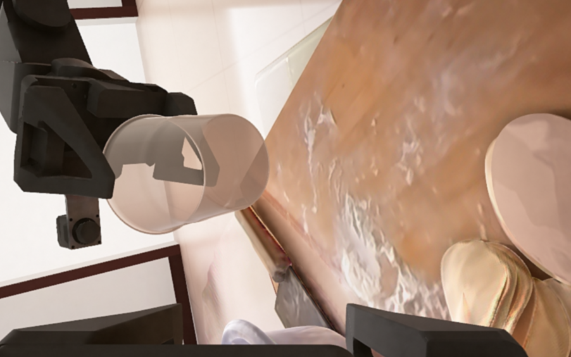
| nearer the camera, the cleaver at (290, 288) or the spot at pixel (491, 200) | The spot at pixel (491, 200) |
| dist the cleaver at (290, 288) to the clear plastic cup at (167, 173) | 31 cm |
| nearer of the spot at pixel (535, 263) and the spot at pixel (261, 208) | The spot at pixel (535, 263) |
| the clear plastic cup at (167, 173) range from camera | 23 cm |
| camera proximity the spot at pixel (550, 248) vs the spot at pixel (282, 125) | The spot at pixel (550, 248) |
| spatial distance the spot at pixel (550, 248) to the spot at pixel (378, 82) | 16 cm |
